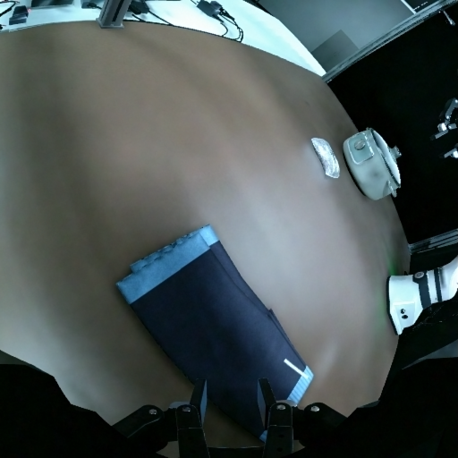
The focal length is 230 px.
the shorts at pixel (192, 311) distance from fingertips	0.110m
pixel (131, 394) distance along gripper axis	0.042m
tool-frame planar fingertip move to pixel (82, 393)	0.144m left, 0.039m down
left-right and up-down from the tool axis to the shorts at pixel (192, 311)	0.042m left, 0.041m up
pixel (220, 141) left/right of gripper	left
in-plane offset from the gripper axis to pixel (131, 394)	0.102m left, 0.046m down
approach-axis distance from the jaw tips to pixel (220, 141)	0.183m
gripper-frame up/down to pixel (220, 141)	0.291m up
